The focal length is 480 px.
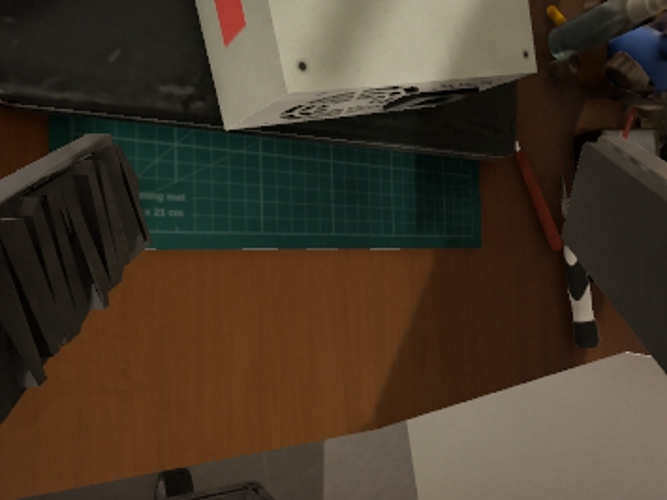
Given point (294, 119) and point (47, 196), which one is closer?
point (47, 196)

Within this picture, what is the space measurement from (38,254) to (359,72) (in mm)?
175

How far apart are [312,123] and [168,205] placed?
0.099 m

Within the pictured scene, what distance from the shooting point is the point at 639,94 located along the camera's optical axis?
0.466m

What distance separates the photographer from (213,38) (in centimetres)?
25.4

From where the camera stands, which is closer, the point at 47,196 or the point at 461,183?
the point at 47,196

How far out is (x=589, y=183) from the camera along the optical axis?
3.06 inches

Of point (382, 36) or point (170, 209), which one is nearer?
point (382, 36)

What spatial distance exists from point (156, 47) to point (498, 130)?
252 mm

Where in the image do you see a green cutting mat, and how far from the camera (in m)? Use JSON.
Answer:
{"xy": [419, 202], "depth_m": 0.365}

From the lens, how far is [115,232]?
81 millimetres

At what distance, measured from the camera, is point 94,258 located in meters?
0.074

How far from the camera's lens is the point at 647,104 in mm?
502

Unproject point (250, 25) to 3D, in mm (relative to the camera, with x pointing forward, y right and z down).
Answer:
(210, -35, -96)

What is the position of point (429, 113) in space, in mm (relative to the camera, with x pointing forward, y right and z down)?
(342, 70, -98)

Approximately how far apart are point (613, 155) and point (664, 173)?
0.010m

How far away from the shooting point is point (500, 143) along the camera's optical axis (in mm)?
376

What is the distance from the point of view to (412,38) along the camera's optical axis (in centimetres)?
22.4
